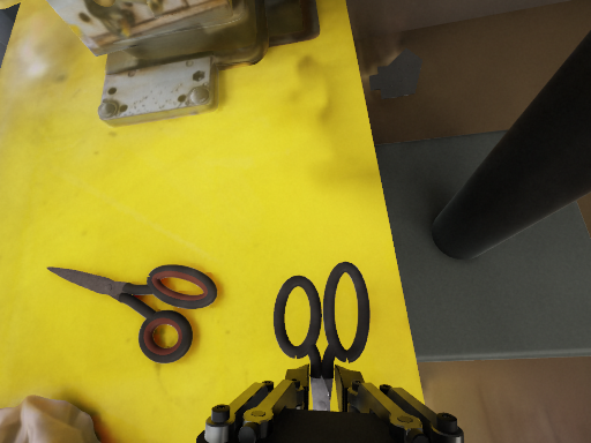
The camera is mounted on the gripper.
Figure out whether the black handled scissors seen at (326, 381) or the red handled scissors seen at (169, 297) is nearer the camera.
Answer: black handled scissors
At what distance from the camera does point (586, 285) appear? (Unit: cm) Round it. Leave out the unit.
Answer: 69
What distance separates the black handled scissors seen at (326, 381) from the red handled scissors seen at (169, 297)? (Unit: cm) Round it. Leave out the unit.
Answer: 17
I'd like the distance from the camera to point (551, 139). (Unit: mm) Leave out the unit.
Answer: 344
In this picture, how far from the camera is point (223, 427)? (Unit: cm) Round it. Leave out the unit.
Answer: 11
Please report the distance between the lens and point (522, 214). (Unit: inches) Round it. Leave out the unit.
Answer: 18
